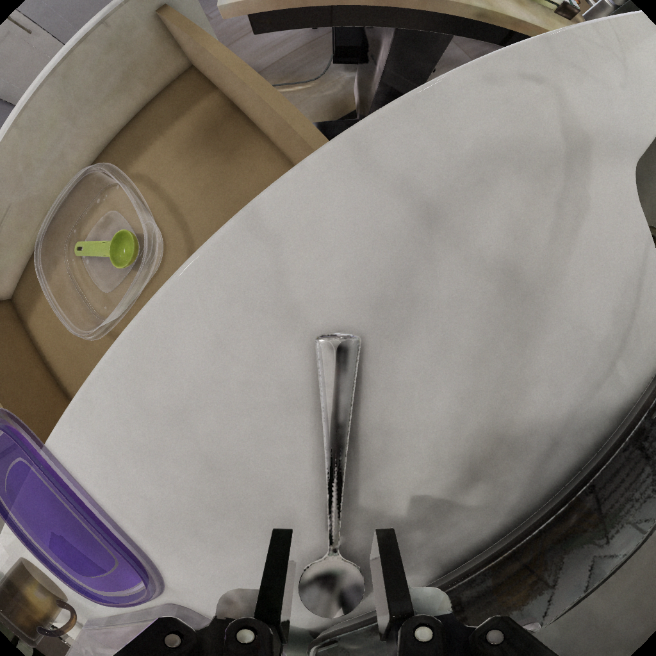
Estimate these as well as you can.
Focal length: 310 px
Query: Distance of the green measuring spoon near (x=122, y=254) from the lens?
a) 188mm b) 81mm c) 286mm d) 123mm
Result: c
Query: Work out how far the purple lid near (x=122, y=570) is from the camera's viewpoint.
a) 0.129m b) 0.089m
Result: a
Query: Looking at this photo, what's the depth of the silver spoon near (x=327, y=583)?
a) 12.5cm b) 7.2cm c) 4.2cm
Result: a
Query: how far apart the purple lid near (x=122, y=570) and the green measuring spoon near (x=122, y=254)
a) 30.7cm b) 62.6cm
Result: a
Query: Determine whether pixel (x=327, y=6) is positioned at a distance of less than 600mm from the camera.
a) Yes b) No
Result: a
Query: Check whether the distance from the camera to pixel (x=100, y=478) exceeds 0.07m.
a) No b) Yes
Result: b
